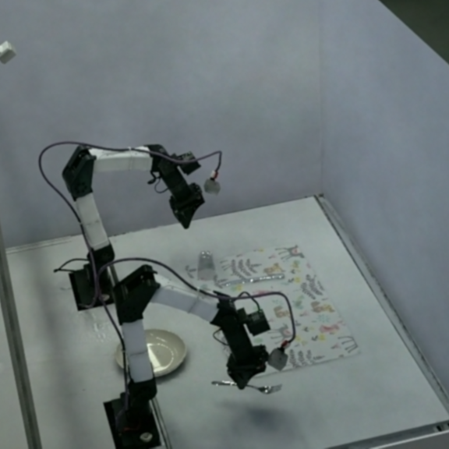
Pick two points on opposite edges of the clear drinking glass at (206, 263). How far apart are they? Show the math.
True span ≈ 8.8 cm
Endpoints: (206, 251), (206, 280)
Span in the image = 280 - 251 = 29 px
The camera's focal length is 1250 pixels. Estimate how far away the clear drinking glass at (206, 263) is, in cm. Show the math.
Distance from the camera = focal length * true span / span in the image = 1250 * 8.8 / 29 = 379.3 cm
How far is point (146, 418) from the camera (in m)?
3.21
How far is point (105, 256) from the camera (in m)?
3.67
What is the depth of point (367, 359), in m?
3.37
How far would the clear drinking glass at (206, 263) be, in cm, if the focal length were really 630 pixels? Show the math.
Distance from the camera = focal length * true span / span in the image = 630 * 8.8 / 29 = 191.2 cm
